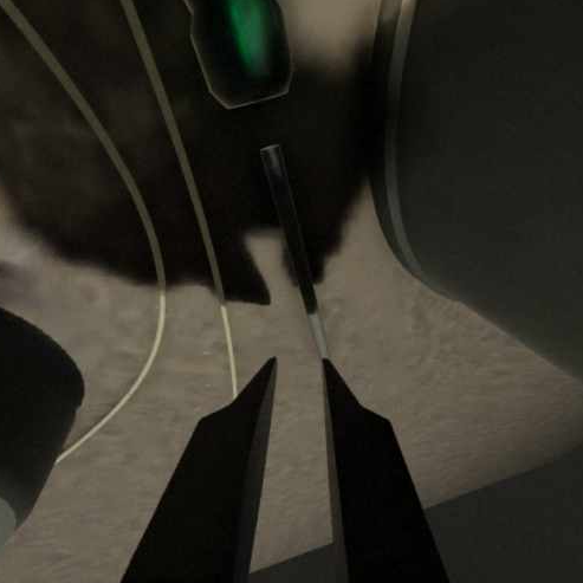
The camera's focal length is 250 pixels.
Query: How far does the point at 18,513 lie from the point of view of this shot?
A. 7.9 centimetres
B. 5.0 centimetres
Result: A
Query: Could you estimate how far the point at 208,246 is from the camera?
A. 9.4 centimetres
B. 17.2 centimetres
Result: A
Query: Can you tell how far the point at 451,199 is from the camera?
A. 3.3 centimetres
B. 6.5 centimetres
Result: B
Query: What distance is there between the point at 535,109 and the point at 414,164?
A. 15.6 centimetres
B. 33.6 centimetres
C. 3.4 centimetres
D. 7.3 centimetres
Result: C
